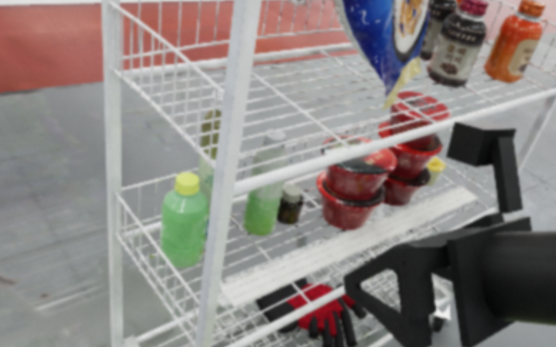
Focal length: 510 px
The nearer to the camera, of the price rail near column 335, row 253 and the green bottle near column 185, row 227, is the green bottle.
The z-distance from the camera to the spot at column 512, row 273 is 11.5 inches.
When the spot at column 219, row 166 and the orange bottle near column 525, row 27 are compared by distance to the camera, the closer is the spot at column 219, row 166.
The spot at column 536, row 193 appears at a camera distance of 71.7 inches.
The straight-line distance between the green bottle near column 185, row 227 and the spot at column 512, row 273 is 18.9 inches.
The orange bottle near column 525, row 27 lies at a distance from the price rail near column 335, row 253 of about 18.4 inches.
